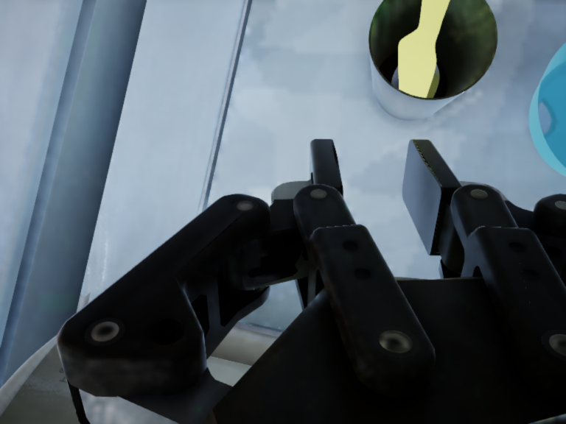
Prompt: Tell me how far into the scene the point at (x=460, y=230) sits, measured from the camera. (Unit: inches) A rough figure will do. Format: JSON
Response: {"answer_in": 5}

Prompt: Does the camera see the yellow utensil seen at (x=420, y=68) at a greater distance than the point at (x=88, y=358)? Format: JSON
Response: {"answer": true}

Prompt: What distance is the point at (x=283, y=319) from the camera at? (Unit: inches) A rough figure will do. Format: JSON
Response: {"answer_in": 16}

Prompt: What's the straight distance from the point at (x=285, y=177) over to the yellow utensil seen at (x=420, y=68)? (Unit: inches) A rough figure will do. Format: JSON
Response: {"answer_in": 5}

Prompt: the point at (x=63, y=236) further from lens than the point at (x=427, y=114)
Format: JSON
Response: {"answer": true}

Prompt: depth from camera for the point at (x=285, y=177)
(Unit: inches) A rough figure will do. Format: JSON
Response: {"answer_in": 17}

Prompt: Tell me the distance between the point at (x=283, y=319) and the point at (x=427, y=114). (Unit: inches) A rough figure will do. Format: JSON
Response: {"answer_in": 8}

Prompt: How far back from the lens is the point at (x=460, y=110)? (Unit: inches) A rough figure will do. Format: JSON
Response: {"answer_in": 16}

